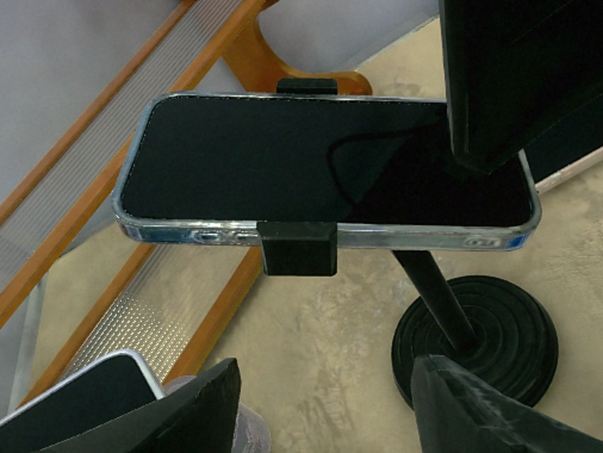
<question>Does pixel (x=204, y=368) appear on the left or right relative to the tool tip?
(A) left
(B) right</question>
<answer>A</answer>
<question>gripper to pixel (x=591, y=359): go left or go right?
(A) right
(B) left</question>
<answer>A</answer>
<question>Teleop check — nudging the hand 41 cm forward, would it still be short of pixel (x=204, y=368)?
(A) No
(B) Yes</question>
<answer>A</answer>
